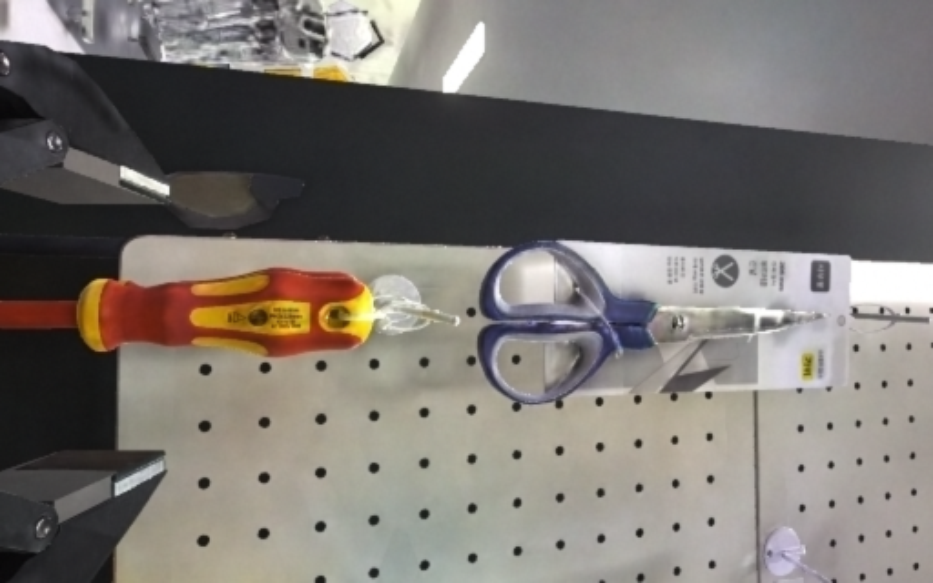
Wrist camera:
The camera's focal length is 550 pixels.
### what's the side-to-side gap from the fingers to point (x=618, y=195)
right 20.6 centimetres

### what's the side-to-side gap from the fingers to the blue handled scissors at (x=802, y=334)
right 27.1 centimetres

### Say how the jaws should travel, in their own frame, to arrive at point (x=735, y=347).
right 22.9 centimetres, down 1.4 centimetres, forward 13.9 centimetres

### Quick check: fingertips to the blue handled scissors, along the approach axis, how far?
about 15.2 centimetres

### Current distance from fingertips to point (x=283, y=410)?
about 15.8 centimetres

